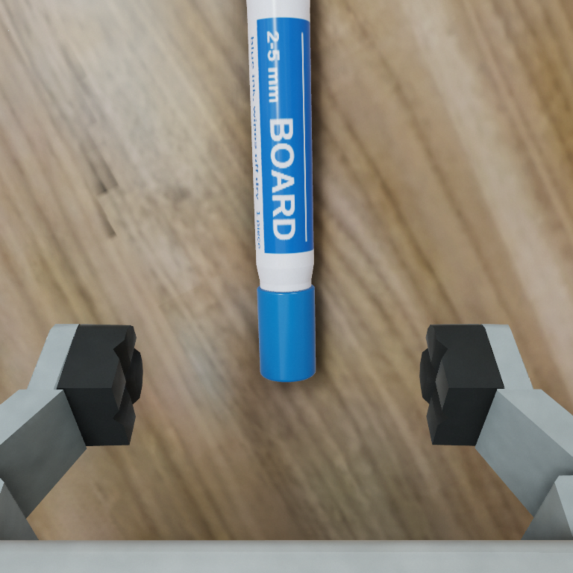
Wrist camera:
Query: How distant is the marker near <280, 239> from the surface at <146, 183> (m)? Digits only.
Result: 0.047
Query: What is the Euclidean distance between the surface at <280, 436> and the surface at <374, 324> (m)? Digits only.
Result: 0.049
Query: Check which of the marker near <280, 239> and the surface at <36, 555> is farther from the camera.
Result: marker near <280, 239>
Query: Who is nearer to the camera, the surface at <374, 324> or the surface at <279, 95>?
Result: surface at <279, 95>
